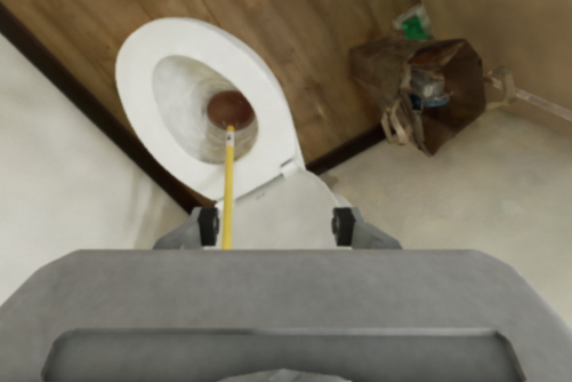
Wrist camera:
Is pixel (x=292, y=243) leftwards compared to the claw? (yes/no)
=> no
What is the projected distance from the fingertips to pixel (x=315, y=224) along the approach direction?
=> Around 32.6 cm to go.
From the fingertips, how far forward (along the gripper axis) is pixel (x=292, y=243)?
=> 31.2 cm more.
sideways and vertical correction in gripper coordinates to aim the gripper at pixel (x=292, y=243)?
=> It's 4.5 cm to the right and 29.6 cm down in the gripper's frame.
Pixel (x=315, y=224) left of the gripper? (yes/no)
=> no
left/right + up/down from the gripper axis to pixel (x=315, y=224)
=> The in-plane displacement from the gripper axis to pixel (x=315, y=224) amounts to 9.2 cm to the right and 26.1 cm down.
